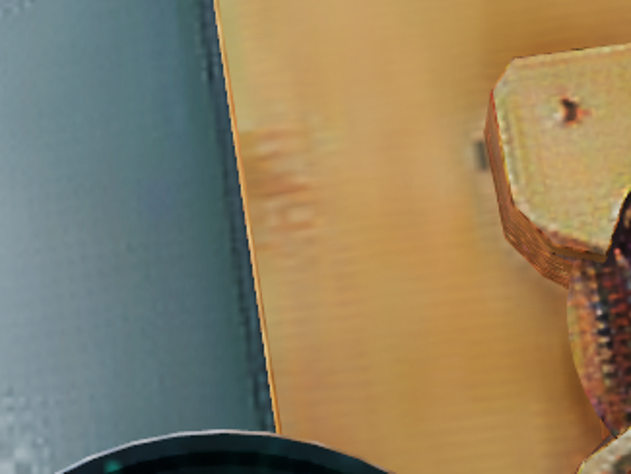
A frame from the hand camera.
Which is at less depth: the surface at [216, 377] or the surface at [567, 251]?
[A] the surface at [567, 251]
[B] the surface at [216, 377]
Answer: [A] the surface at [567, 251]
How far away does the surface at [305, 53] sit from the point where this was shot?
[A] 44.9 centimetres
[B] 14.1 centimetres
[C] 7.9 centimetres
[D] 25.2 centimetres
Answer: [D] 25.2 centimetres
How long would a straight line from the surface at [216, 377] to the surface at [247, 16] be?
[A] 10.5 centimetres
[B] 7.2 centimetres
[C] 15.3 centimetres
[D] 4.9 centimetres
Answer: [D] 4.9 centimetres
